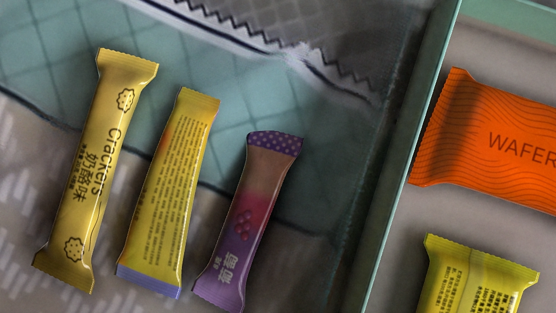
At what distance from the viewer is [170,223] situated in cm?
30.7

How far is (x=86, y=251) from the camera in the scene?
30.5 cm

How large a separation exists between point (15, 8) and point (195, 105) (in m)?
0.12

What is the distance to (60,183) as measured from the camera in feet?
1.04

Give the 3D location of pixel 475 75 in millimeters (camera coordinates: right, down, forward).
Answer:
(108, -45, 324)

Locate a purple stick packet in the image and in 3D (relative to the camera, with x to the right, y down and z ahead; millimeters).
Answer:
(228, 263), at (-26, 56, 308)

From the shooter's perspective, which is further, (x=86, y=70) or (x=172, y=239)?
(x=86, y=70)

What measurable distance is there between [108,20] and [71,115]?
0.187ft

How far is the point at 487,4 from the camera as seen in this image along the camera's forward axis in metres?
0.29

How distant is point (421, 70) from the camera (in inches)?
11.96

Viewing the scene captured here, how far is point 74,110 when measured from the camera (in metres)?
0.33

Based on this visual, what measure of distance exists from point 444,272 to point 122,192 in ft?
0.57

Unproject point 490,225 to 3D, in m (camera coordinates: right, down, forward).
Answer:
(0.116, 0.038, 0.321)

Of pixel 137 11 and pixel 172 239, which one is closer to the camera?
pixel 172 239

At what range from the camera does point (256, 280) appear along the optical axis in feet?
1.05

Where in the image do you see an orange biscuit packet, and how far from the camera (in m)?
(490, 144), 0.304 m

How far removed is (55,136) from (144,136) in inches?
2.01

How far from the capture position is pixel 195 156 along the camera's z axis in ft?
1.02
